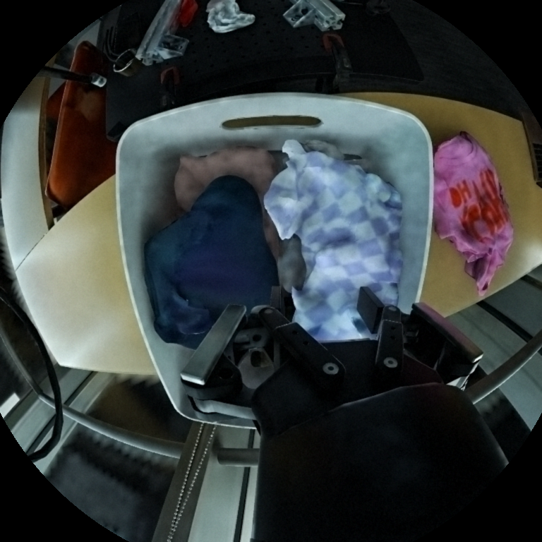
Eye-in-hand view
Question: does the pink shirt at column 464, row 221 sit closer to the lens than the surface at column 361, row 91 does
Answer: yes

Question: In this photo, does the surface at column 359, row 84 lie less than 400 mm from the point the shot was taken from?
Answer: no

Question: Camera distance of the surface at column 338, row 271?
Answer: The depth is 20.1 cm.

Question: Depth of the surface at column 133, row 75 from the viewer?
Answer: Maybe 21.1 cm.

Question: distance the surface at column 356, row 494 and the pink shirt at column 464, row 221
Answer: My estimate is 42.5 cm.

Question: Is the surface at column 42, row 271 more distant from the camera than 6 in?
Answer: yes

